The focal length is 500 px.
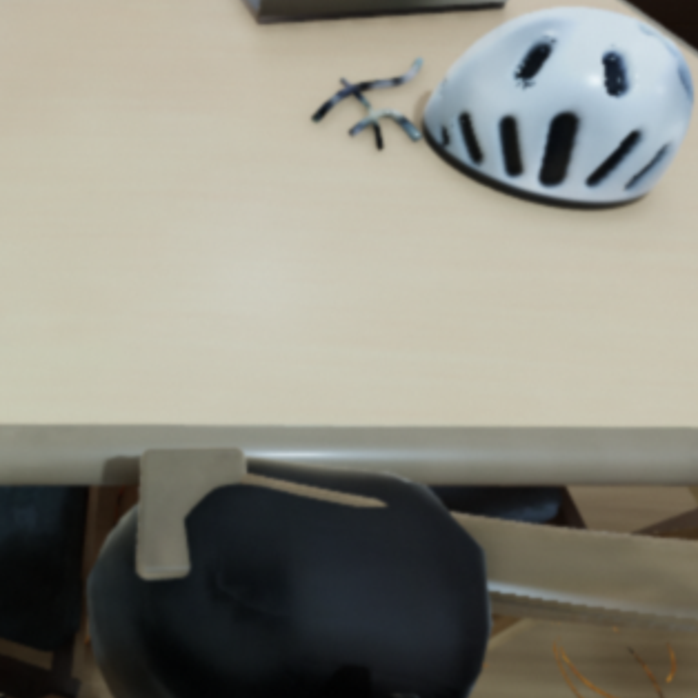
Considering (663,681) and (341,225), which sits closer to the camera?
(341,225)

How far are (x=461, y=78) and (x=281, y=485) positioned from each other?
1.298ft

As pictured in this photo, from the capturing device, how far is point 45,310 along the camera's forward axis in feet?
0.88

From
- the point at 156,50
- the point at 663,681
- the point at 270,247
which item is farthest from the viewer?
the point at 663,681

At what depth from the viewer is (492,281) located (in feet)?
1.27

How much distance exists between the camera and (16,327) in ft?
0.84

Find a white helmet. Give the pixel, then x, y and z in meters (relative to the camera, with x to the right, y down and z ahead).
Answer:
(583, 70), at (0.151, -0.209, 0.393)

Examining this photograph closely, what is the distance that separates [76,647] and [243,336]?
38.6 cm

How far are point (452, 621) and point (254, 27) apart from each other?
61.3 centimetres

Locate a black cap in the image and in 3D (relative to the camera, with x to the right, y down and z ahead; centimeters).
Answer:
(390,605), at (0.4, 6.1, 14.7)

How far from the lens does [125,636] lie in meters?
0.16

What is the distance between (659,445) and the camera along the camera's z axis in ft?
1.13

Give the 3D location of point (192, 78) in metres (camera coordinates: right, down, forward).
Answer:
(-0.165, -0.283, 0.446)

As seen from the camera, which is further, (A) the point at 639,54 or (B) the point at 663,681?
(B) the point at 663,681

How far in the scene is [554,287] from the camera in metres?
0.40

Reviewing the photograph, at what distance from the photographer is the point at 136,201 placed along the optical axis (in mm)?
337

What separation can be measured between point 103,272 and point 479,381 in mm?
243

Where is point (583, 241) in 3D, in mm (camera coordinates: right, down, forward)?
(157, -93, 436)

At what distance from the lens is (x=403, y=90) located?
20.33 inches
